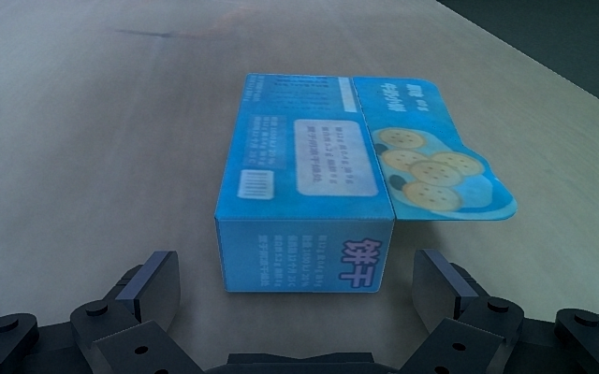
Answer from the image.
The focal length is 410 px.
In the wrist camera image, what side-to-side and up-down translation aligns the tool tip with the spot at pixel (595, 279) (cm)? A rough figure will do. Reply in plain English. 12 centimeters right and 1 centimeter down should do it.
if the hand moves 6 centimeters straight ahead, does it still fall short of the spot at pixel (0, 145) Yes
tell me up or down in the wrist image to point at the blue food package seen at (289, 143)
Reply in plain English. Up, in the camera frame.
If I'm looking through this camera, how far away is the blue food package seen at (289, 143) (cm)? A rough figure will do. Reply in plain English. 17 centimeters, roughly.
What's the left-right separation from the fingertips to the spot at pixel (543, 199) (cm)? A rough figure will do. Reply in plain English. Probably 12 centimeters right.
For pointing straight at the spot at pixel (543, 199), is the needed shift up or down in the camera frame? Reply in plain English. In the picture, up.
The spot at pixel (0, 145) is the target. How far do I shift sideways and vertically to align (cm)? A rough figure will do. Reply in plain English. 17 centimeters left and 3 centimeters up.
